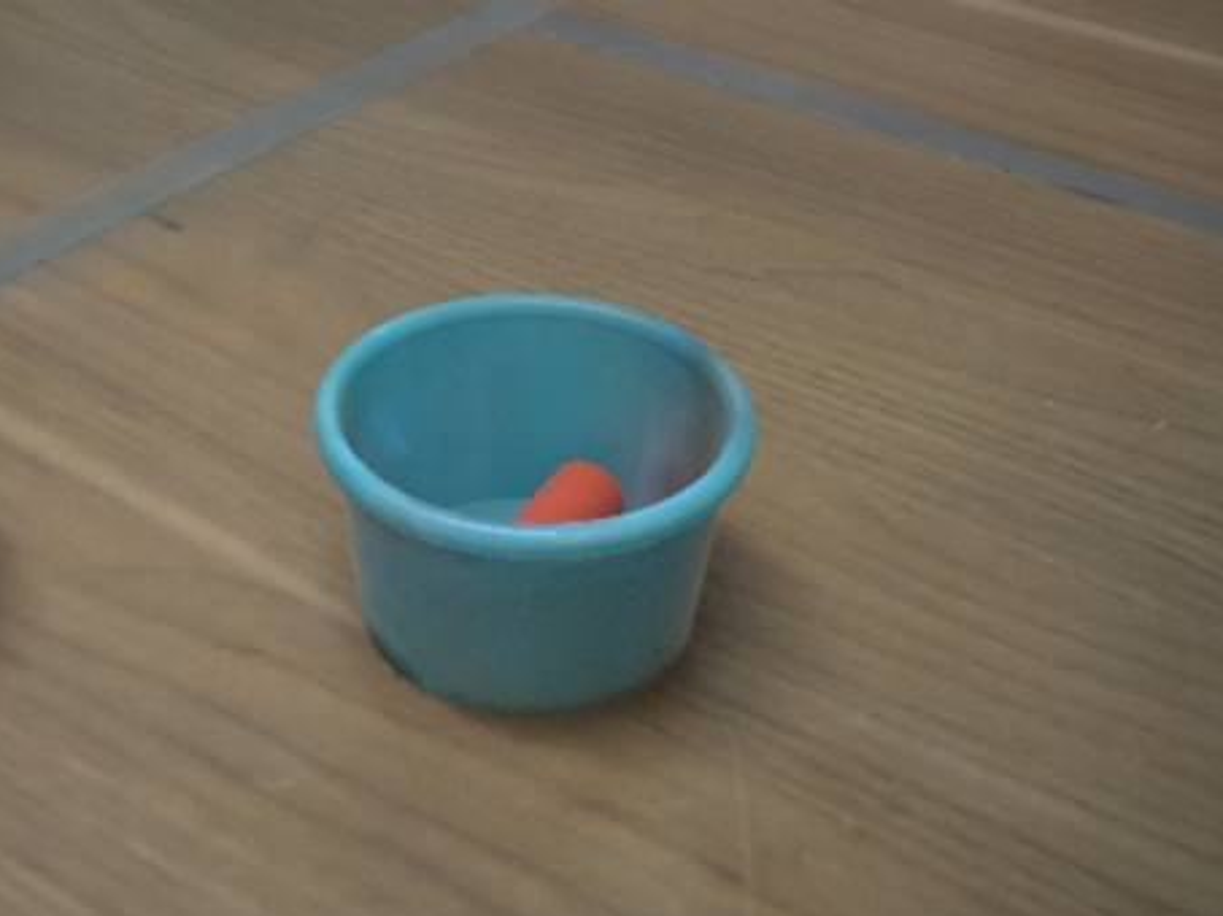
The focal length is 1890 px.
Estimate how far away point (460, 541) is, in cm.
29.1
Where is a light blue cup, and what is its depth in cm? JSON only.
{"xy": [427, 458], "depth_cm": 35.4}
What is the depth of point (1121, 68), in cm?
54.0
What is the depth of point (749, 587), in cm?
34.9
